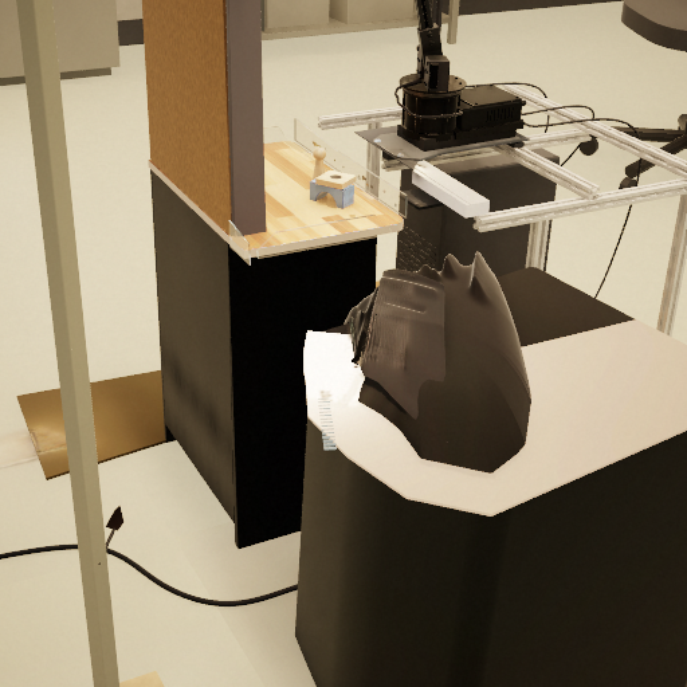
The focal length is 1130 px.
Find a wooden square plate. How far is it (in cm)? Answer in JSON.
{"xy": [337, 179], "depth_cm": 165.0}
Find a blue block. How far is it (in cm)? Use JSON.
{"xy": [345, 193], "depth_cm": 164.1}
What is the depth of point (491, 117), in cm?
183.1
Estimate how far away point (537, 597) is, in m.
1.22
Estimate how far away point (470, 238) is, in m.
2.07
